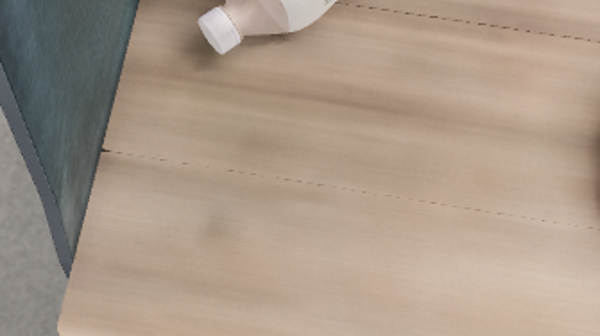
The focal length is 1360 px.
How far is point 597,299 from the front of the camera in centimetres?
98.2

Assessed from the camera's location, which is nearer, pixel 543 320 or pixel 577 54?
pixel 543 320

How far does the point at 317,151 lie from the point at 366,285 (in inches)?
4.32

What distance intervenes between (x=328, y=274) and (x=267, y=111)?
13.6 cm

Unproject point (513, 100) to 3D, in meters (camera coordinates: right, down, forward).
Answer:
(0.161, -0.051, 1.034)

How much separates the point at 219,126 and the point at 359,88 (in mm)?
110

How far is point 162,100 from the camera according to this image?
1.04 metres

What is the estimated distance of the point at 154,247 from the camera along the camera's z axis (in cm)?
100.7

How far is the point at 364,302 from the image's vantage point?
98.7 centimetres

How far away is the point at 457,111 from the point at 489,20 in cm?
8.0

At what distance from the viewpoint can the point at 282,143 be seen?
1.03m

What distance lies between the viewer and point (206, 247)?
1005 mm

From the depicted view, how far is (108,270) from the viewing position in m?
1.00

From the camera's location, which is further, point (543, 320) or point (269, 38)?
point (269, 38)

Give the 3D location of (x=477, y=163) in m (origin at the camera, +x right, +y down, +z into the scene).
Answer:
(0.132, -0.003, 1.019)

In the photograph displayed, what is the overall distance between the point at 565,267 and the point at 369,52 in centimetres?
22.0

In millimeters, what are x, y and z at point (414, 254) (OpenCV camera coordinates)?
(84, 63, 998)

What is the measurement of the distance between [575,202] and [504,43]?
137 millimetres

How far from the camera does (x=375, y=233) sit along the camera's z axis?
100.4 centimetres

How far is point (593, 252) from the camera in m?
0.99
